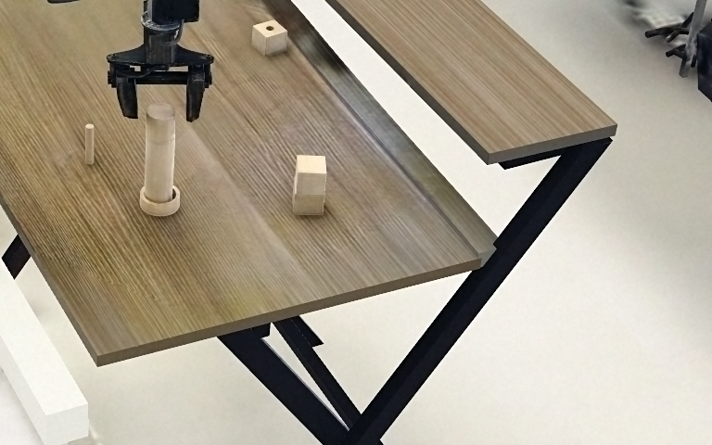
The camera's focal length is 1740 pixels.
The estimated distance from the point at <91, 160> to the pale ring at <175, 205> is 0.12 m.
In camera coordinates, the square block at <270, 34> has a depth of 2.01 m.
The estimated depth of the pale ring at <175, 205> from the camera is 1.77 m.
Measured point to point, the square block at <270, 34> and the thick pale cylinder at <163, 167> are 0.33 m apart.
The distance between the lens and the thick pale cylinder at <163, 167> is 1.74 m.
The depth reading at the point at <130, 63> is 1.67 m.
